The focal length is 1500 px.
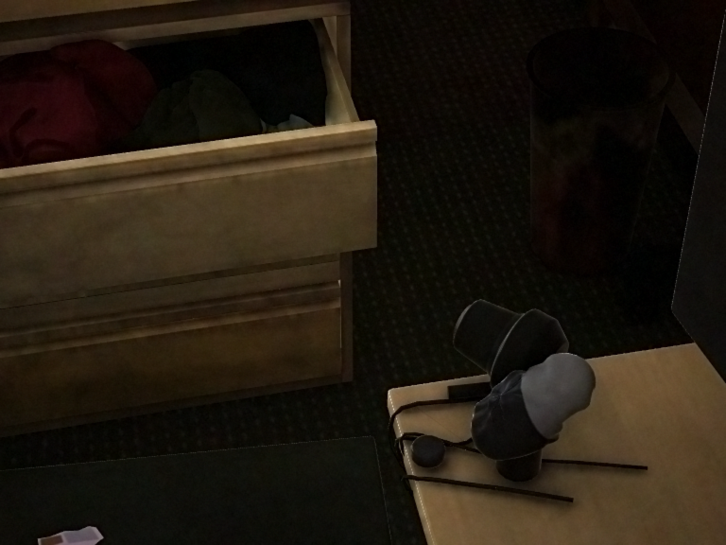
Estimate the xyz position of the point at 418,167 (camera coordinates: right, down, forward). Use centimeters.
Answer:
(11.3, -21.5, 305.2)

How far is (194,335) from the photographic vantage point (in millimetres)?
2432

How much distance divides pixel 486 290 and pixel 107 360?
73.9 centimetres

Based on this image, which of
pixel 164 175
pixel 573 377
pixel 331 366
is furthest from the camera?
pixel 331 366

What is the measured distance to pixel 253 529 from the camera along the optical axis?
1777 millimetres

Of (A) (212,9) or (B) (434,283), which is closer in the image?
(A) (212,9)

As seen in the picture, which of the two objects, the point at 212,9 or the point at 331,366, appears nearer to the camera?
the point at 212,9

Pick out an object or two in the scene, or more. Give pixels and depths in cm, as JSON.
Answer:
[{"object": "drawer", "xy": [54, 250], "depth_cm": 192.9}, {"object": "small black disc", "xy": [428, 453], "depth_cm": 143.9}, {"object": "waste basket", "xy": [607, 152], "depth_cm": 258.8}]

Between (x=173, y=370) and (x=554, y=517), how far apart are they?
1182 mm

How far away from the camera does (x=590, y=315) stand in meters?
2.721

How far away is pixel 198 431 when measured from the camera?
2516 mm

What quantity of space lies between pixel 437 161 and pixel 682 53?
1.800 ft

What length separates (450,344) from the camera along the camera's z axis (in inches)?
104.99

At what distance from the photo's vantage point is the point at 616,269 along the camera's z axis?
2815 mm

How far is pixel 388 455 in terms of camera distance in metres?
2.474

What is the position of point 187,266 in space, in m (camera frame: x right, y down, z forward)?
(-0.234, -0.008, 1.995)

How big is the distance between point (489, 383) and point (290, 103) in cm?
76.4

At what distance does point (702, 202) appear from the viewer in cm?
130.6
